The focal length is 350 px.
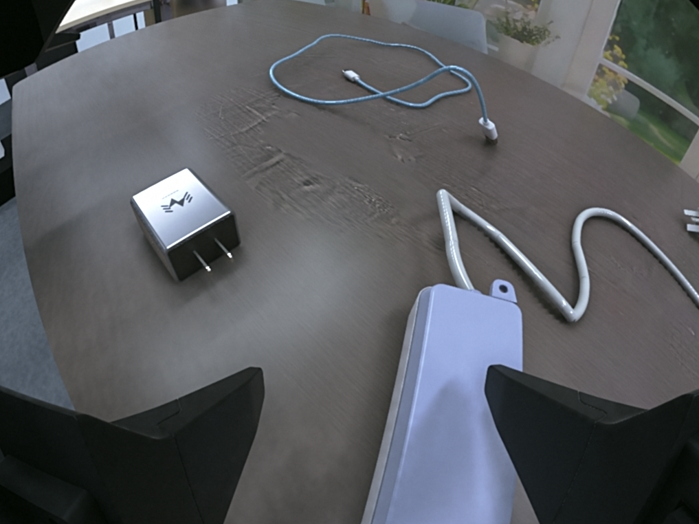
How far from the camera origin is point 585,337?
17.1 centimetres

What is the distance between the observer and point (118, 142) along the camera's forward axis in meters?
0.249

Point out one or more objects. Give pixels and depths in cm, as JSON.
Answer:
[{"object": "power strip cord", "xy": [454, 257], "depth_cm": 16.5}, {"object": "light blue usb charging cable", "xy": [489, 134], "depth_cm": 27.6}, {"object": "silver charger adapter", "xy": [197, 214], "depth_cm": 16.4}]

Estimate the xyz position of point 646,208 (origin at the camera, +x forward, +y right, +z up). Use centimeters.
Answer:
(27.3, 30.8, 5.5)

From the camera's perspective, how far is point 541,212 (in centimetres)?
23.8

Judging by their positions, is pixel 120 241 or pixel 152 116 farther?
pixel 152 116

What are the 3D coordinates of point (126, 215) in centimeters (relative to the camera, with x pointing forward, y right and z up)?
(19.6, -14.4, 3.0)

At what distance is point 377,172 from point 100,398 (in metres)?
0.218

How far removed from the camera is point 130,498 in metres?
0.039

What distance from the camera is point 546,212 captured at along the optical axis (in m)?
0.240

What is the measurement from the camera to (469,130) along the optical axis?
305mm

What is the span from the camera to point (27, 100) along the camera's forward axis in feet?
1.052

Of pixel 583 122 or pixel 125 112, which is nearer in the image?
pixel 125 112

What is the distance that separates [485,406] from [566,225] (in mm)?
185

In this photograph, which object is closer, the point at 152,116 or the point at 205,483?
the point at 205,483

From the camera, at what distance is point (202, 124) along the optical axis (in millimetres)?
269

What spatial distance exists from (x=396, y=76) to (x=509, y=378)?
1.241 feet

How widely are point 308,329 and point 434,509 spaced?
9.7cm
